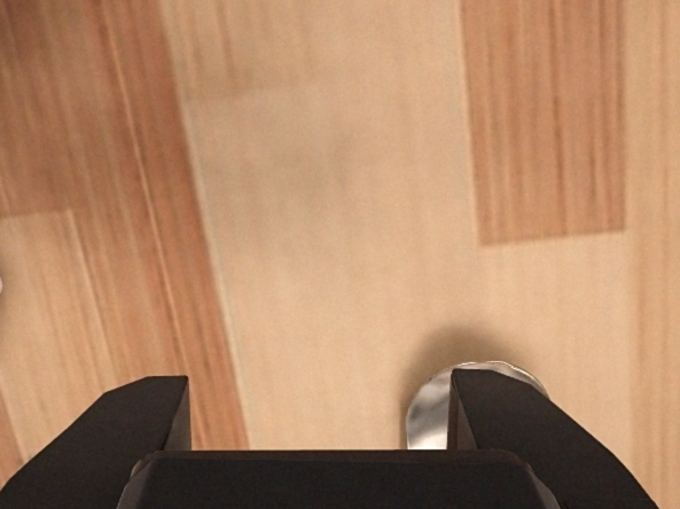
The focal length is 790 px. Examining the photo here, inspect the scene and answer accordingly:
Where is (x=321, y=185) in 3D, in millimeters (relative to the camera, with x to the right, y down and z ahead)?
(-4, -15, 171)

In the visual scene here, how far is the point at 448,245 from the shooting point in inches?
6.82

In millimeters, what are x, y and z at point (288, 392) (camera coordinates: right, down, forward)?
(-12, 33, 188)

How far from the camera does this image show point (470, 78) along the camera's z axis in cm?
16.1

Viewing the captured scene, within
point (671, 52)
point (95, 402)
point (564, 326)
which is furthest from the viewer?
point (564, 326)

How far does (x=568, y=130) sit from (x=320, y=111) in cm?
5.1

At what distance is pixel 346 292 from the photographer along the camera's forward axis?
0.586ft

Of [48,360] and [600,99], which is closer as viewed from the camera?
[600,99]

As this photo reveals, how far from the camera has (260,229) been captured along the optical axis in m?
0.17

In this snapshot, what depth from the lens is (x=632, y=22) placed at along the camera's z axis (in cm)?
15.6

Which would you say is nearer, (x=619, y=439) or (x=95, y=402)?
(x=95, y=402)

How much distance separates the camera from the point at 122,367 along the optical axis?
0.19 meters

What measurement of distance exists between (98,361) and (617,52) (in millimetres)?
135

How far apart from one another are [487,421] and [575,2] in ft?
0.30

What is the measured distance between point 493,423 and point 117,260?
0.11 metres

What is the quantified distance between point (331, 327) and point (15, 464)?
0.09 meters

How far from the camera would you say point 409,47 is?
0.525 feet

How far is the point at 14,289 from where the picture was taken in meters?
0.18

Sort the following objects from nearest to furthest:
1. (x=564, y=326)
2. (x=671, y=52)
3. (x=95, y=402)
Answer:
(x=95, y=402) < (x=671, y=52) < (x=564, y=326)

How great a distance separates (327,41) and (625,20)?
2.28 inches

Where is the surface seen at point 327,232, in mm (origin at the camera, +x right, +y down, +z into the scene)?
(-3, -5, 174)

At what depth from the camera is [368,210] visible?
17.2cm

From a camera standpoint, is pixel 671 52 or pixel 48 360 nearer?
pixel 671 52
